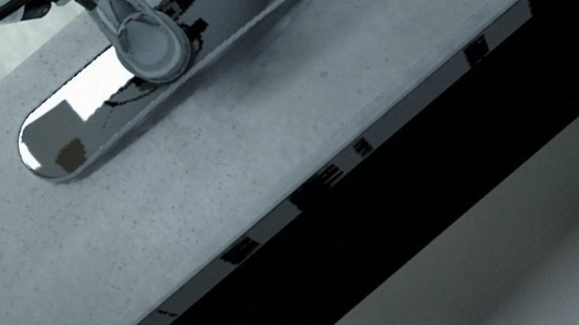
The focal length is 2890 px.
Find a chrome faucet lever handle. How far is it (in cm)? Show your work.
Position in the image: (148, 48)
Edges: (115, 51), (150, 6)
Span in pixels = sqrt((150 - 115)^2 + (51 - 6)^2) = 57 px
Physical span: about 4.1 cm
Depth = focal length * physical span / span in pixels = 2890 * 4.1 / 57 = 207.9 cm
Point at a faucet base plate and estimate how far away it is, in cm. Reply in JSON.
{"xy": [77, 139], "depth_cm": 207.2}
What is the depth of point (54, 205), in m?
2.080
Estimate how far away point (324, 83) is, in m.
2.071
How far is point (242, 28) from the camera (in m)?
2.069
